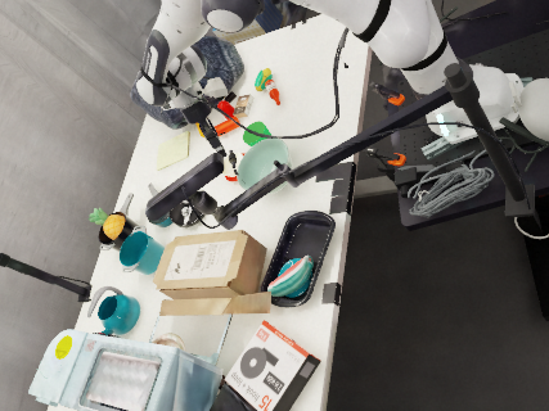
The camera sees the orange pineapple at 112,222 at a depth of 6.1 feet.
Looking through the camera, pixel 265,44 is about 6.7 feet away.
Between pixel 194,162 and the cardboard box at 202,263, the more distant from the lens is pixel 194,162.
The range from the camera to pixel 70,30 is 7.7 feet.
